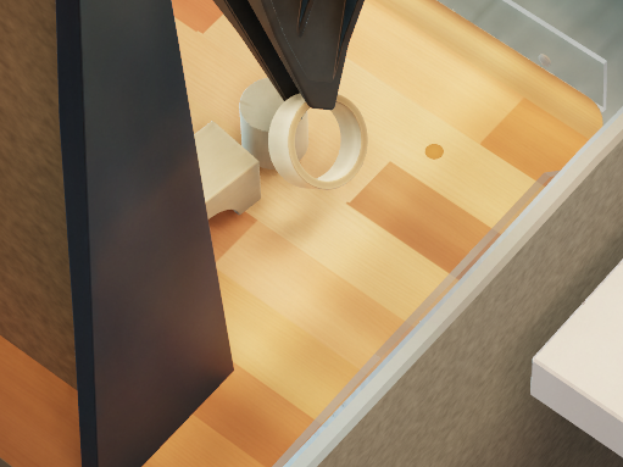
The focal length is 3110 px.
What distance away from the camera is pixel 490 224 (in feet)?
4.31

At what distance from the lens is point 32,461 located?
4.122 feet

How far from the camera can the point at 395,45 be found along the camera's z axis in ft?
4.48

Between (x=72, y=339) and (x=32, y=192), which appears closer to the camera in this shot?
(x=32, y=192)

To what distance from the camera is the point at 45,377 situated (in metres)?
1.28

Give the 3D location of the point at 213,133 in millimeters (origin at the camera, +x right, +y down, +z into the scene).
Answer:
(-41, -42, 1307)

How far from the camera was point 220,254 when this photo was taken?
1309 millimetres

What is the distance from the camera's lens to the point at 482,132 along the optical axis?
1.34 m

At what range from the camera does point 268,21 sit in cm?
124.9

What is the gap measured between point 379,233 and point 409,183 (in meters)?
0.03

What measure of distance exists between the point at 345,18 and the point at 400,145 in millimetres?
86

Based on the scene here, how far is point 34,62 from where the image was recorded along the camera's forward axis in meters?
1.08

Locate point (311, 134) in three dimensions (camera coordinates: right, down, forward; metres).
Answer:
(0.000, -0.043, 1.341)

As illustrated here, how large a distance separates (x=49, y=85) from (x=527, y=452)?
26.7 cm

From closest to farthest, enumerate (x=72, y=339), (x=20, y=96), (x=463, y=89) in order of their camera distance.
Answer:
(x=20, y=96)
(x=72, y=339)
(x=463, y=89)

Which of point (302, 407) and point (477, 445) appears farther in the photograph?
point (302, 407)

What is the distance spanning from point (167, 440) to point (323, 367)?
0.235 feet

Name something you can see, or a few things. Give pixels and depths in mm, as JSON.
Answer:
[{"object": "hollow ring", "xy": [352, 140], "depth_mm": 1296}]
